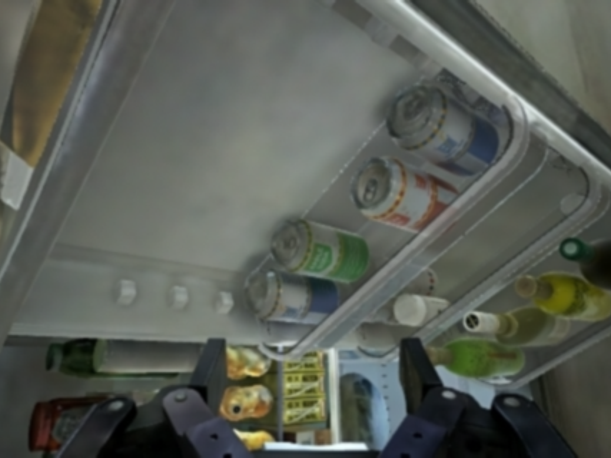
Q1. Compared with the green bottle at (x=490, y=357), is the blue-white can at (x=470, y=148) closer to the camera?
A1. Yes.

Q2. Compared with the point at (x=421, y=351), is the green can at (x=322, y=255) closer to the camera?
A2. No.

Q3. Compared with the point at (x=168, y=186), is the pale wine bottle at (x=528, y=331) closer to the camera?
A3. No.

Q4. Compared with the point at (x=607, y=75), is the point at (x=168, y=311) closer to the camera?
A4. Yes.

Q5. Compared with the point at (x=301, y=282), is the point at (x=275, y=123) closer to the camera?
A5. Yes.

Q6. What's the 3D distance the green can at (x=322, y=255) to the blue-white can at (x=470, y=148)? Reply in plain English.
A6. It comes to 201 millimeters.

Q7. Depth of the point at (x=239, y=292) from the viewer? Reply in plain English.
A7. I'd estimate 611 millimeters.

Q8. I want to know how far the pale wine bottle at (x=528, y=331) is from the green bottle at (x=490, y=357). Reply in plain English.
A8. Close to 84 millimeters.

